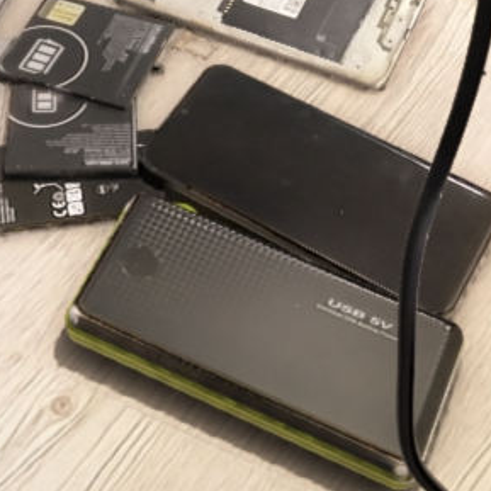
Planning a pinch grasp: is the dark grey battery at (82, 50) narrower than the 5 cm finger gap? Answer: no
